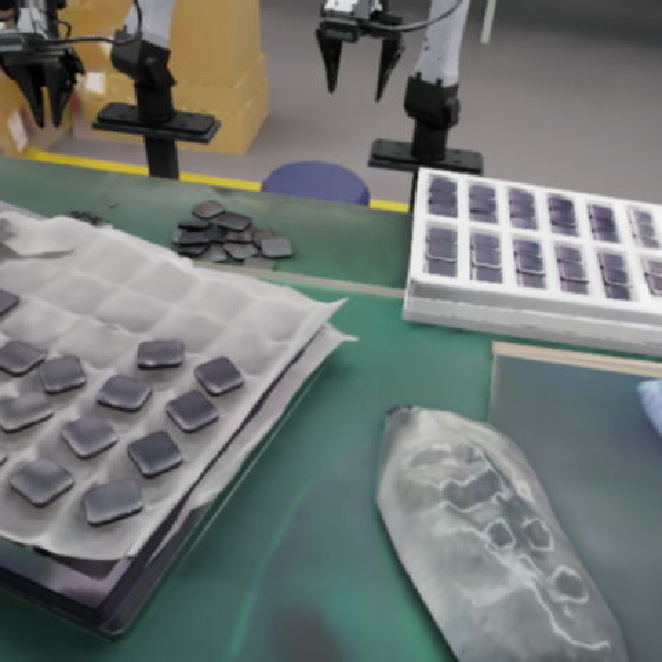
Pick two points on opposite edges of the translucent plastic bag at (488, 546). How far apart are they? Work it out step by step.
Actual size ≈ 15.0 cm
Endpoints: (415, 587), (552, 511)
Size in pixels = √((552 - 415)² + (587 - 511)²) = 157 px
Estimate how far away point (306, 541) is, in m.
0.63
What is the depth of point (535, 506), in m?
0.63
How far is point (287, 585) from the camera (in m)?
0.59
